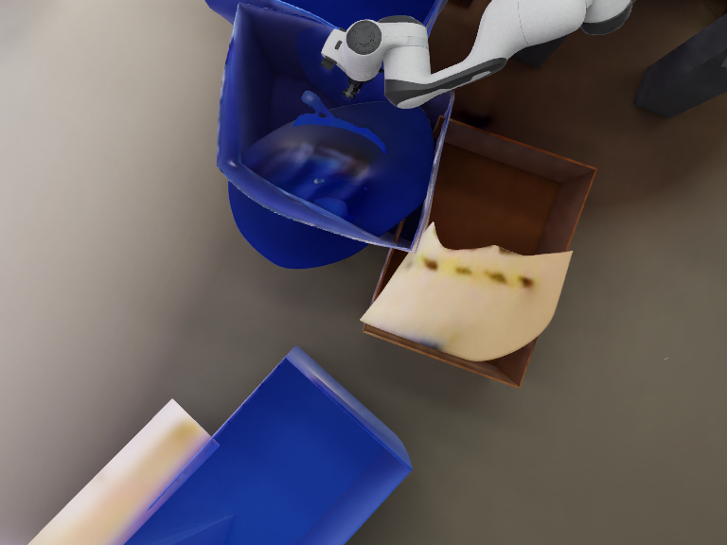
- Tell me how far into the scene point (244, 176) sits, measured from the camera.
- 219 cm
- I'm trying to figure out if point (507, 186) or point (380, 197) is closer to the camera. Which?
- point (380, 197)
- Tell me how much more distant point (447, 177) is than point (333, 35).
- 110 cm
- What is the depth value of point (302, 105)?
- 280 cm
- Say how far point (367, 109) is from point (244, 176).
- 43 cm
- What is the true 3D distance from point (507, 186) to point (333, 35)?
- 126 cm
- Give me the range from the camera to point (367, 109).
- 234 cm
